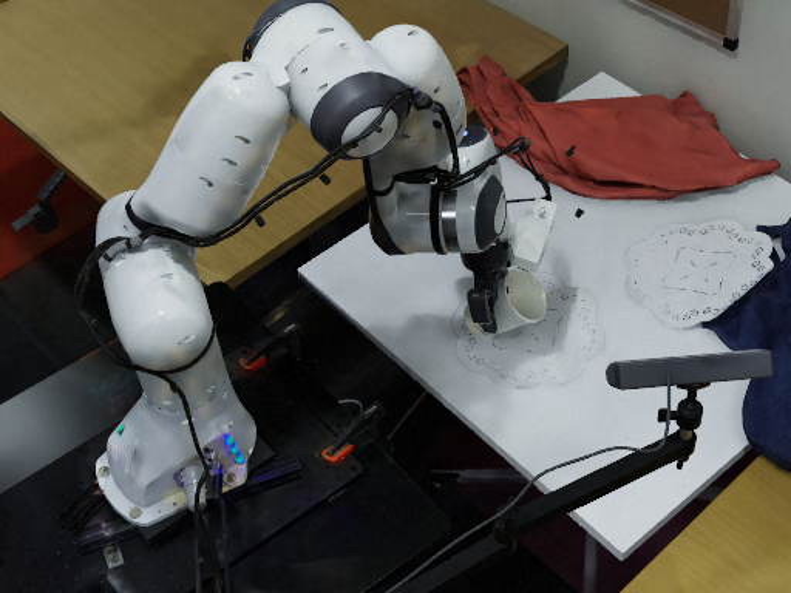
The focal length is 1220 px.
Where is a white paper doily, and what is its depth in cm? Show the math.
Location: (683, 303)
Edge pixels: (625, 279), (770, 269)
Span in pixels = √((770 − 625)² + (279 − 269)²) = 145 px
Real span ≈ 23.2 cm
Distance = focal length × real span / span in pixels = 1220 × 23.2 / 145 = 195.2 cm
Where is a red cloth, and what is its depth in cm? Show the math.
Location: (609, 130)
Edge pixels: (477, 115), (774, 169)
Span in pixels = √((774 − 477)² + (169 − 115)²) = 302 px
Real span ≈ 54.4 cm
Distance = focal length × real span / span in pixels = 1220 × 54.4 / 302 = 219.8 cm
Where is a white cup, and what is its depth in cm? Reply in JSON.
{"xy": [532, 304], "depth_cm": 190.8}
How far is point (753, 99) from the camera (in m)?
2.18
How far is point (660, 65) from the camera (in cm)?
231.4
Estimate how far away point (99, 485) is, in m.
1.65
